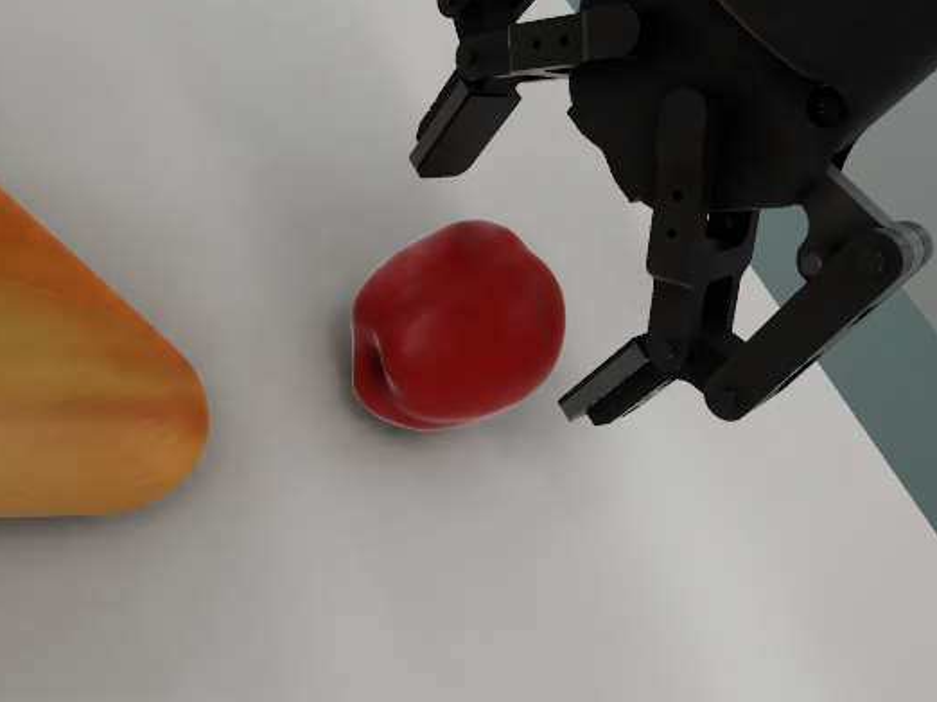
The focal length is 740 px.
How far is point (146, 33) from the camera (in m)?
0.284
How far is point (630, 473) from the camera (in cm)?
29.6
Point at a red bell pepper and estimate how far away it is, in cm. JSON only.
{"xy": [449, 345], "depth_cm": 21.1}
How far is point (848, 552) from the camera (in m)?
0.348
